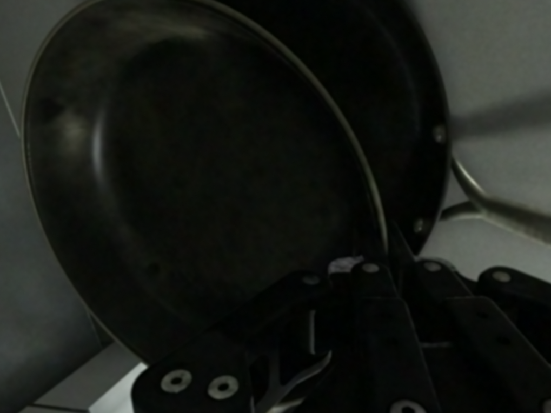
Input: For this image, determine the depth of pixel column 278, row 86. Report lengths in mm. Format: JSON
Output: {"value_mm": 186}
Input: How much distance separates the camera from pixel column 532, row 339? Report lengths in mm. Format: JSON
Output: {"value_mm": 121}
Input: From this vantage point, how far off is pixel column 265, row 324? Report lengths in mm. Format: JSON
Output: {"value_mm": 104}
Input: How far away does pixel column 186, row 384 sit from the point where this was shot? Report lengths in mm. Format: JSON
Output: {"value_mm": 87}
